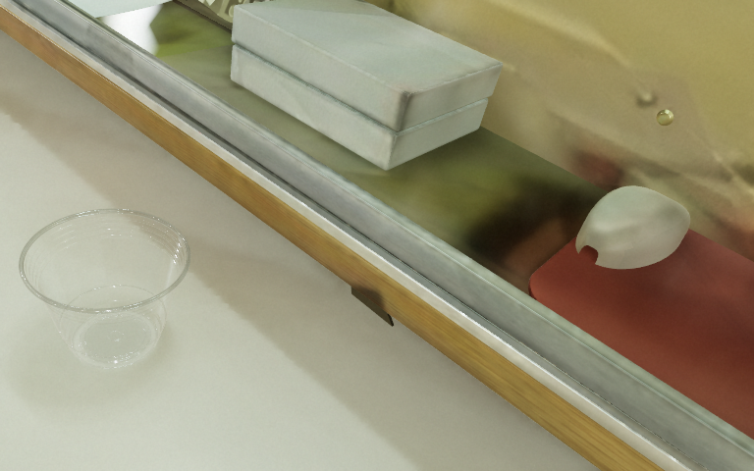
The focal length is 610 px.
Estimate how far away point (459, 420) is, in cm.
41.6
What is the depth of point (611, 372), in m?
0.294
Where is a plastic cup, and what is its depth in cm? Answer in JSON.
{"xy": [120, 284], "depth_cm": 42.6}
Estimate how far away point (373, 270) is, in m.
0.358
